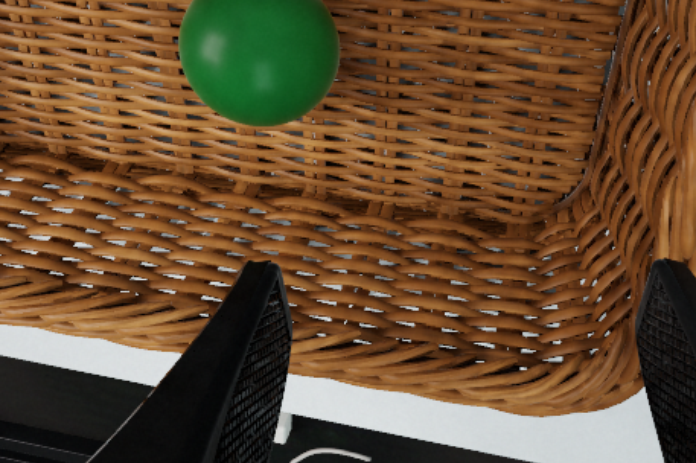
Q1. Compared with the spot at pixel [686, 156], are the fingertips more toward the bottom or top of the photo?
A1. Bottom

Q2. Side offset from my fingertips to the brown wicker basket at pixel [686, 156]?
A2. Right by 5.0 centimeters

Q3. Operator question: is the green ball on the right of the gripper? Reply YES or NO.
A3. NO

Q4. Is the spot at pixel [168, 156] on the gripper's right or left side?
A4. Left

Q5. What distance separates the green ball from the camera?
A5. About 17.3 centimeters

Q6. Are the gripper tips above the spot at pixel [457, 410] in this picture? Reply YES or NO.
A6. YES

